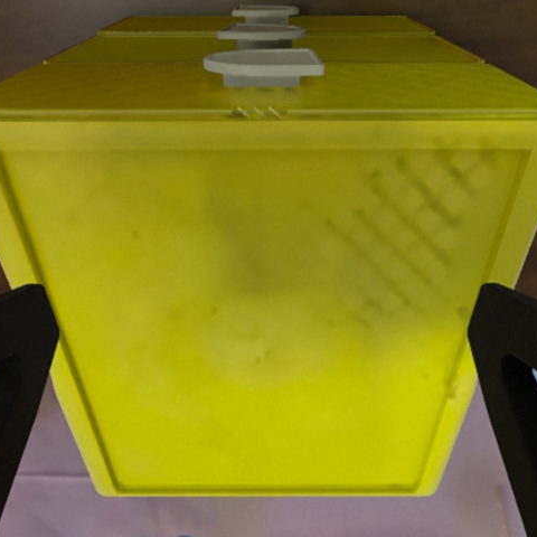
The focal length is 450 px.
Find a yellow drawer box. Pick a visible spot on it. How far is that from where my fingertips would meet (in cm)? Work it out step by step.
Where the fingertips would meet: at (263, 307), depth ≈ 9.6 cm
Yellow drawer box: at (225, 200), depth ≈ 14.7 cm
Forward = object depth − fingertip depth = 14.7 − 9.6 = 5.1 cm
Right of the fingertips ≈ -1.3 cm
Down from the fingertips ≈ -3.0 cm
Straight-line distance = √(forward² + right² + down²) = √(5.1² + (-1.3)² + (-3.0)²) = 6.1 cm
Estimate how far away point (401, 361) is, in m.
0.190
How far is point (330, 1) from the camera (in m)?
0.304
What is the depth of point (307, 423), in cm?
21.4
